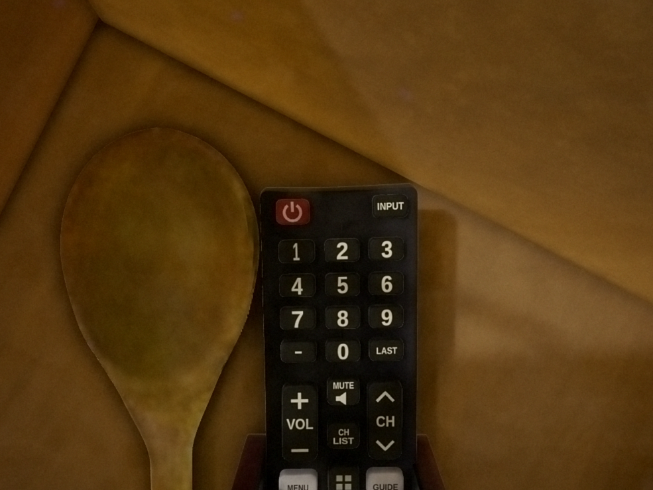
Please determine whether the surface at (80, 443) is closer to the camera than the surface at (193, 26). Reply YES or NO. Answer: NO
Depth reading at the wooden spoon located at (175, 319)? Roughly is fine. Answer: 5 inches
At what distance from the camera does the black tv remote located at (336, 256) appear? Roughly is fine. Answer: 4 inches
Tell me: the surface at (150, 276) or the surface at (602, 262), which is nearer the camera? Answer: the surface at (150, 276)
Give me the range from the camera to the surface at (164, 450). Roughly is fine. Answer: 5 inches
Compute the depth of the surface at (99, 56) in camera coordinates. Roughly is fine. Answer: 5 inches
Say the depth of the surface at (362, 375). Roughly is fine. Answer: 4 inches
